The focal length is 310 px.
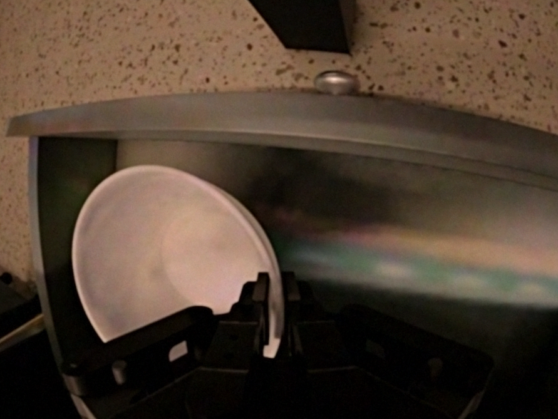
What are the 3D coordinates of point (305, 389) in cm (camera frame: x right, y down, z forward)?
(0.7, 4.4, 6.6)

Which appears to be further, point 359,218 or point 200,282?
point 359,218

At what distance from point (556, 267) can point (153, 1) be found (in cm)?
101.4

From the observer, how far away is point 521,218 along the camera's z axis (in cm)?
19.3

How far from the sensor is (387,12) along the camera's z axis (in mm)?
537

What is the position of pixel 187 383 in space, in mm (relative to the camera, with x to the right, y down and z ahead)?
(-24, 44, 67)

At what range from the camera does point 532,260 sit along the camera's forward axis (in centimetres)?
19.3

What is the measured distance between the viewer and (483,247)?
20.6cm

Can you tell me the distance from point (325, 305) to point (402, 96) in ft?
1.598

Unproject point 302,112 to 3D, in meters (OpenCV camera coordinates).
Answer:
(0.009, -0.037, 0.114)

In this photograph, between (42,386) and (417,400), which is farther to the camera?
(42,386)

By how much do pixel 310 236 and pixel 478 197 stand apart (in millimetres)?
139

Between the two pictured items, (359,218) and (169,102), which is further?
(359,218)

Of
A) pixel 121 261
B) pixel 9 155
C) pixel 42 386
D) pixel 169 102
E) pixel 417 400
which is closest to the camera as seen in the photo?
pixel 417 400

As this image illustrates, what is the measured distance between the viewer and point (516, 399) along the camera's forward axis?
0.205 metres

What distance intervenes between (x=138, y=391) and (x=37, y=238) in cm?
22.5

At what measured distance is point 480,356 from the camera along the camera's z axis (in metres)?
0.067

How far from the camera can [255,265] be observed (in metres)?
0.185

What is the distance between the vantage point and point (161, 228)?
0.194 meters

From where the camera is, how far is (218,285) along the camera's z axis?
194mm

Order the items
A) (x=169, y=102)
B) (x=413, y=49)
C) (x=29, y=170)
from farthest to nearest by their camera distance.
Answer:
(x=413, y=49)
(x=29, y=170)
(x=169, y=102)

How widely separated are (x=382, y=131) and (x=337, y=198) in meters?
0.132

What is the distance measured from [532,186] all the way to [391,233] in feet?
0.424
